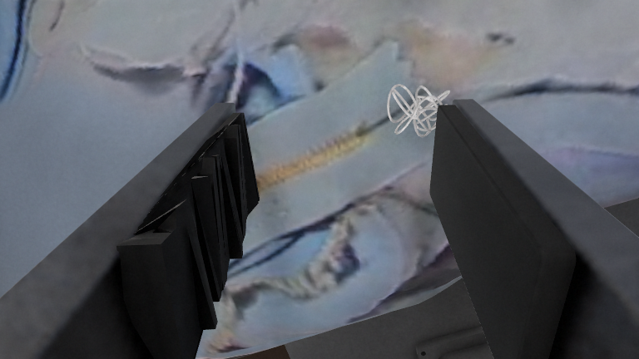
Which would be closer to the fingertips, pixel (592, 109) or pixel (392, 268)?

Pixel (392, 268).

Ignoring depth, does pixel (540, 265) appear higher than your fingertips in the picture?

No.

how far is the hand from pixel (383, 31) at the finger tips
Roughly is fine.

About 5 centimeters.

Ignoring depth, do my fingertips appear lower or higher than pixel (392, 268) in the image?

Higher.

